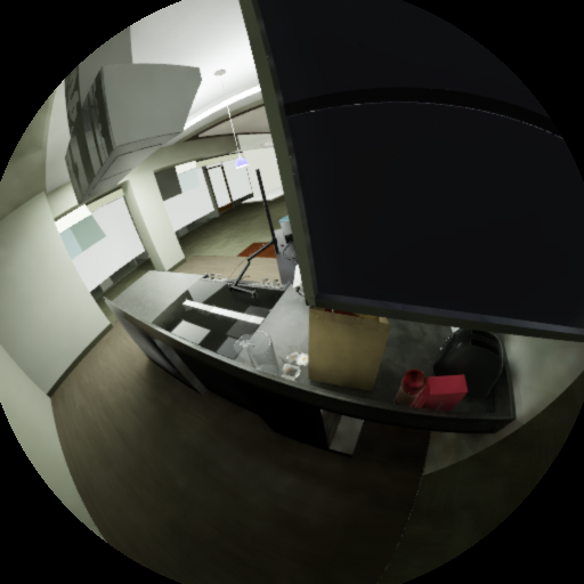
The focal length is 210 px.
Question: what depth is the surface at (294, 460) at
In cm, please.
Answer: 114.1

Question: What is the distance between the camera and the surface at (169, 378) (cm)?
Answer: 188.1

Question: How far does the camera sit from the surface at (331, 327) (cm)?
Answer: 57.4

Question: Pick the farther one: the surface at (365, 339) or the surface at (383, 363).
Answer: surface at (383, 363)

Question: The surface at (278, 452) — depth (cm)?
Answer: 120.5

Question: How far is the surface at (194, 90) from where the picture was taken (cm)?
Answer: 47.2

